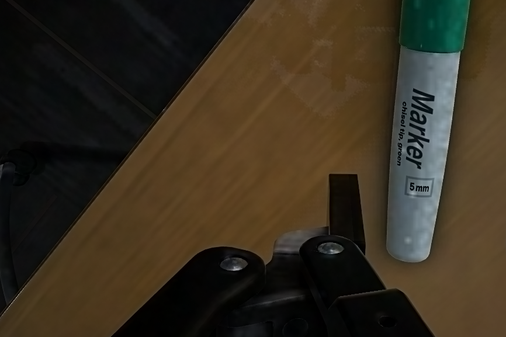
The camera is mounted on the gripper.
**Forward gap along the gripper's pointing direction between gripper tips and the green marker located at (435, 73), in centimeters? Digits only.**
6.2

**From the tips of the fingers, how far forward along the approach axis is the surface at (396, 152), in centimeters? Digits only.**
6.8

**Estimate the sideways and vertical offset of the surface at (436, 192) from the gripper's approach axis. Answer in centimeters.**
right: 1.3, down: 2.3

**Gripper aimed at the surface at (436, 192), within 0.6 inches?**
No

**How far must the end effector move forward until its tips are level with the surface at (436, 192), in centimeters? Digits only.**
6.5

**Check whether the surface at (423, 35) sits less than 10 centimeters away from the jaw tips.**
Yes

